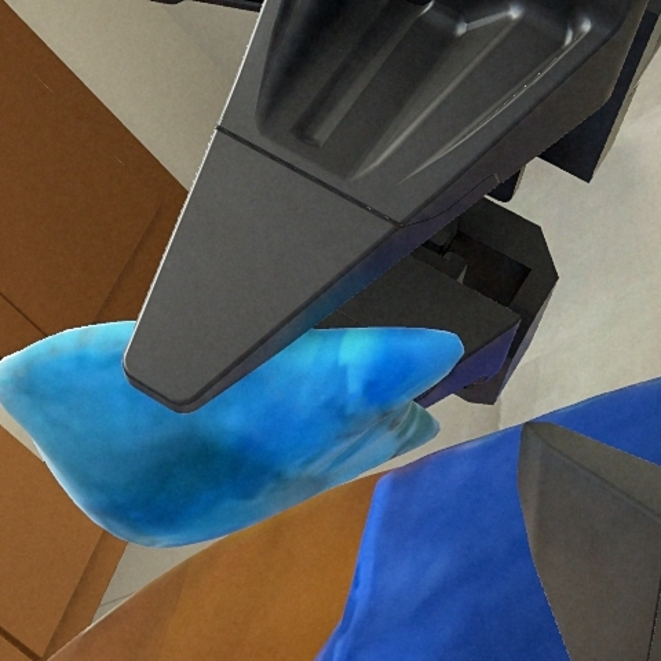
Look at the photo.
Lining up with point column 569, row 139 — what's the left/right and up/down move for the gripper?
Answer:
6.1 centimetres to the right and 2.2 centimetres up, roughly.
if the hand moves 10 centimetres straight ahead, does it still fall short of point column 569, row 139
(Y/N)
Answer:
N
